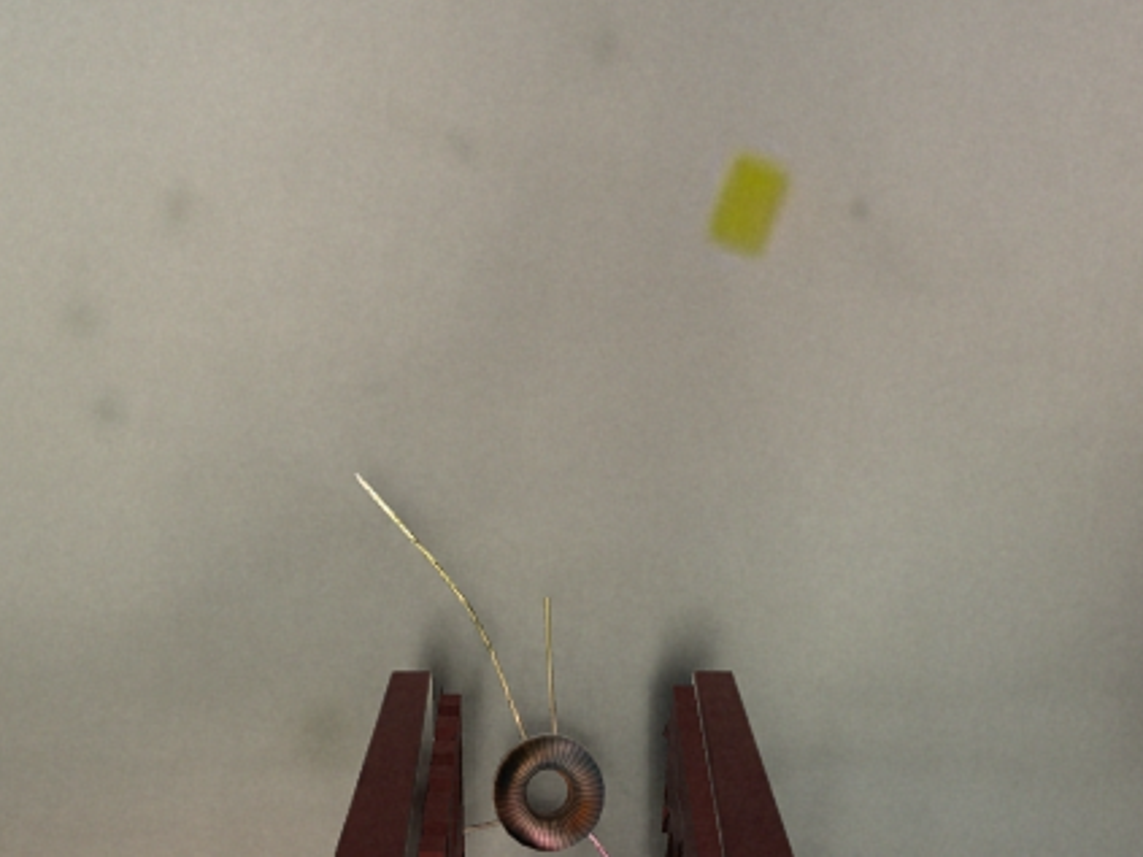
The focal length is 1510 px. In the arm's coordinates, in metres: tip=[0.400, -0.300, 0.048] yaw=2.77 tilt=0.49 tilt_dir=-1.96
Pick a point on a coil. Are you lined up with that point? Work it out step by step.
Coil: at (509, 815)
Where the gripper would land: (559, 758)
Error right in the picture: about -0.005 m
Error up in the picture: about -0.006 m
Picture right, in the arm's axes = (cos(yaw), sin(yaw)) = (cos(2.77), sin(2.77)) = (-0.932, 0.363)
Picture up, in the arm's axes = (-sin(yaw), cos(yaw)) = (-0.363, -0.932)
Move = error right * picture right + error up * picture up = -0.005 * (-0.932, 0.363) + (-0.006) * (-0.363, -0.932) = (0.007, 0.004) m
Target = tip + move = (0.400, -0.300) + (0.007, 0.004) = (0.407, -0.296) m
Distance to move = sqrt(0.007^2 + 0.004^2) = 0.008 m
Lined up (within 0.02 m)? 0.008 < 0.02, so yes
